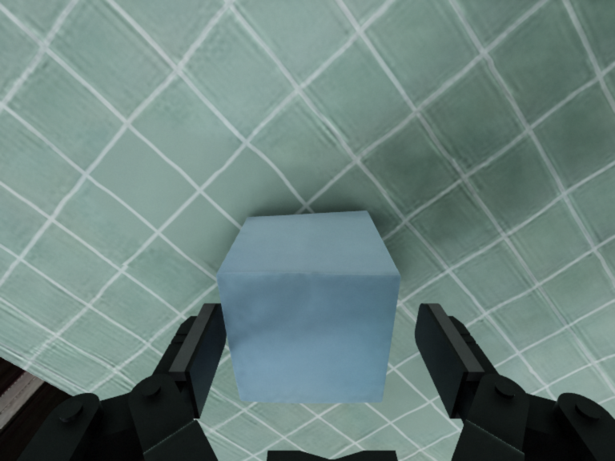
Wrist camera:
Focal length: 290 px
The surface at (52,226) appears at a camera distance of seventeen centimetres.
The planar move that aligns the end effector with the surface at (395,14) is three centimetres right and thirteen centimetres up.
Measured along the approach axis, the fingertips are short of the surface at (416,420) by five centimetres.
